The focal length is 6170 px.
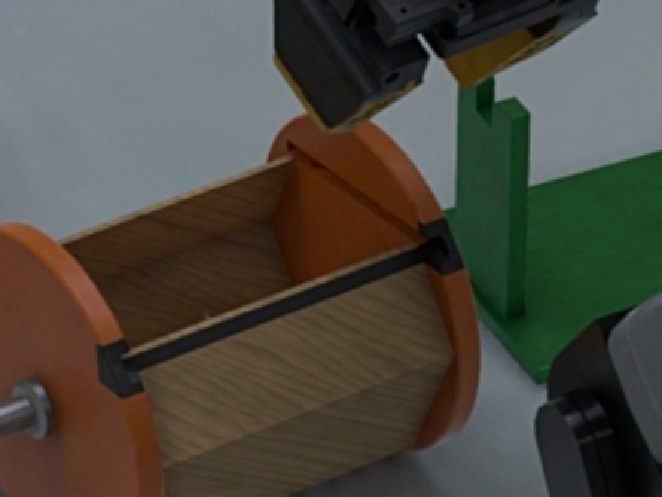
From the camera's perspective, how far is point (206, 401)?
7.049 ft

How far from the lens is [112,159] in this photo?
242.1 cm

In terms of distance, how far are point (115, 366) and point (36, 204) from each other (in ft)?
0.926

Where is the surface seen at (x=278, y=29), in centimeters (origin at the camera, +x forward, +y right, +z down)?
(213.0, -1.8, -7.6)

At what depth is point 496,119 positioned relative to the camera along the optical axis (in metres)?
2.280

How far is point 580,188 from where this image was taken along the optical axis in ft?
7.846

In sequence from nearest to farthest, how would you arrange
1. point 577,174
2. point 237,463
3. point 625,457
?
point 625,457 < point 237,463 < point 577,174

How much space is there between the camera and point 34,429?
217.4 centimetres

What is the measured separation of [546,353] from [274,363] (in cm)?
17.3

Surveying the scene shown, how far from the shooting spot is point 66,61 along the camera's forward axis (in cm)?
247.8

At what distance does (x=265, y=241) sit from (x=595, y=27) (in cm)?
27.0

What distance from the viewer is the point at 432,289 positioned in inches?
86.32

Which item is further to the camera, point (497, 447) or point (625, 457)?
point (497, 447)

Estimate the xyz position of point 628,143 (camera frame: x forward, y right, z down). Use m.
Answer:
(2.432, 0.117, -0.041)

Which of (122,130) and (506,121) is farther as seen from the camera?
(122,130)

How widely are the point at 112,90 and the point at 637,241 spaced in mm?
235

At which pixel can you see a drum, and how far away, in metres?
(342,351), 2.174 metres

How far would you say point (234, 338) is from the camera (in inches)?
84.86
